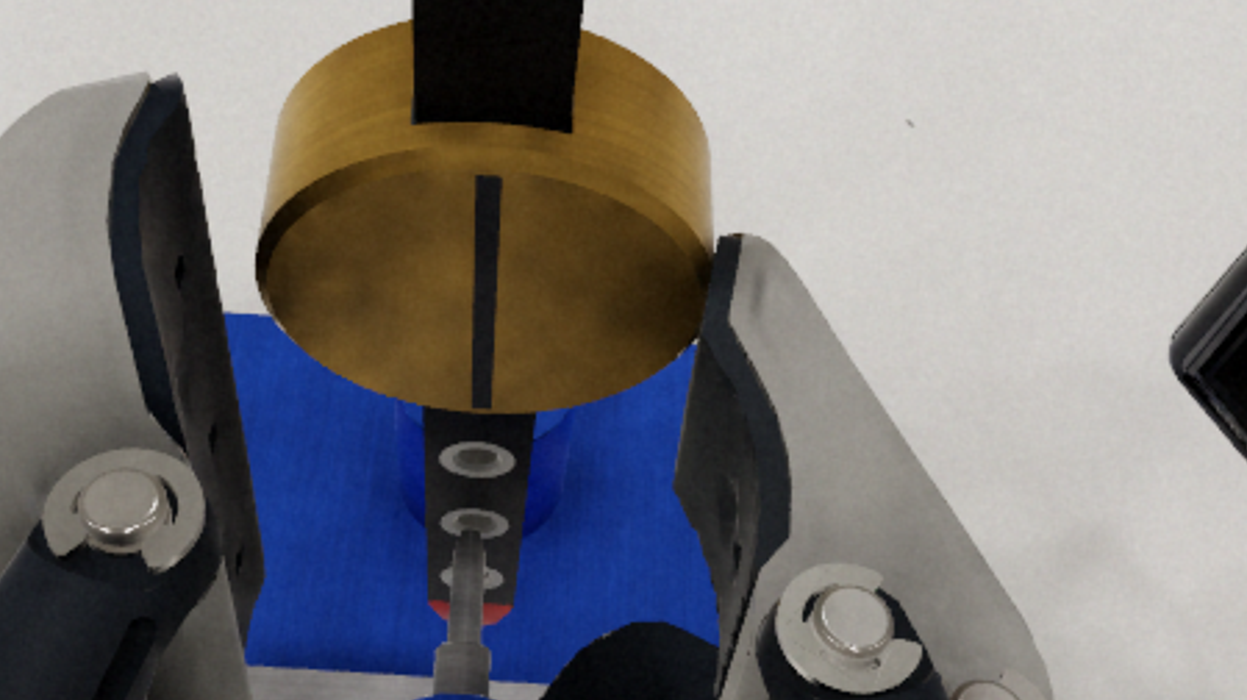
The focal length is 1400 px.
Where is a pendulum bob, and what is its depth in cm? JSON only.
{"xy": [623, 273], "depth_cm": 11.7}
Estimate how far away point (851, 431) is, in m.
0.104
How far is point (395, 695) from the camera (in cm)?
26.4
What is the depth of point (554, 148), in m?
0.106
